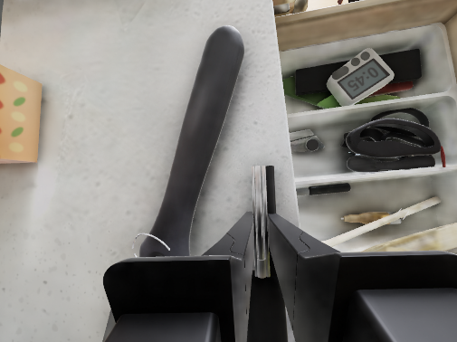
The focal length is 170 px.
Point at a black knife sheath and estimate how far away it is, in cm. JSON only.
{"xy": [316, 76], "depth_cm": 26.1}
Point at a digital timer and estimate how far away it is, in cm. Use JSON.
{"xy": [360, 81], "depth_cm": 23.6}
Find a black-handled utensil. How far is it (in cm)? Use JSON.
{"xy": [229, 44], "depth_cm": 11.4}
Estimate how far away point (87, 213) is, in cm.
13.8
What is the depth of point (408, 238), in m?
0.207
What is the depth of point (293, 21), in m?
0.202
